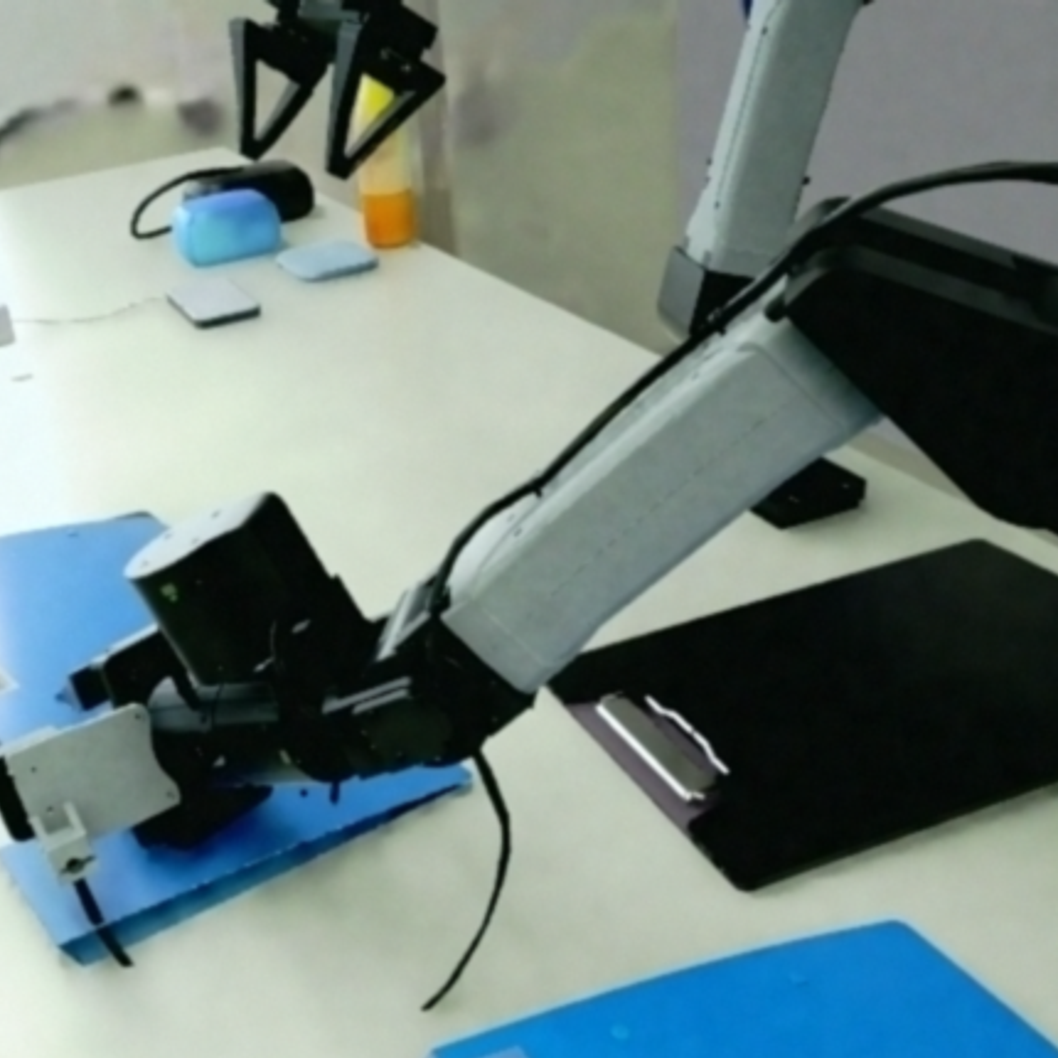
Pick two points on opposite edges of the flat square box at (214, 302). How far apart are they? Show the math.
True size ≈ 8.1 cm
Opposite edges: (177, 311), (250, 295)
Size in pixels = √((250 − 177)² + (311 − 295)²) = 75 px
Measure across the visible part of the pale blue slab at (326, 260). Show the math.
True size ≈ 10.2 cm
Opposite edges: (283, 269), (371, 252)
Size in pixels = √((371 − 283)² + (269 − 252)²) = 90 px
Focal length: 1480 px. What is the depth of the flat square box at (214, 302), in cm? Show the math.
Distance = focal length × true size ÷ size in pixels = 1480 × 8.1 ÷ 75 = 159.8 cm
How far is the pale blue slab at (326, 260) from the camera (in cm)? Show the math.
Distance = focal length × true size ÷ size in pixels = 1480 × 10.2 ÷ 90 = 167.7 cm
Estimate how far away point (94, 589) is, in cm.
95.9
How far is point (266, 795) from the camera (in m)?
0.746
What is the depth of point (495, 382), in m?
1.312
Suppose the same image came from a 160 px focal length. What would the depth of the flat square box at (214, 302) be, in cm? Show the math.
Distance = focal length × true size ÷ size in pixels = 160 × 8.1 ÷ 75 = 17.3 cm
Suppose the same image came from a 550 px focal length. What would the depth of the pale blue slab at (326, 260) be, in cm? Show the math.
Distance = focal length × true size ÷ size in pixels = 550 × 10.2 ÷ 90 = 62.3 cm
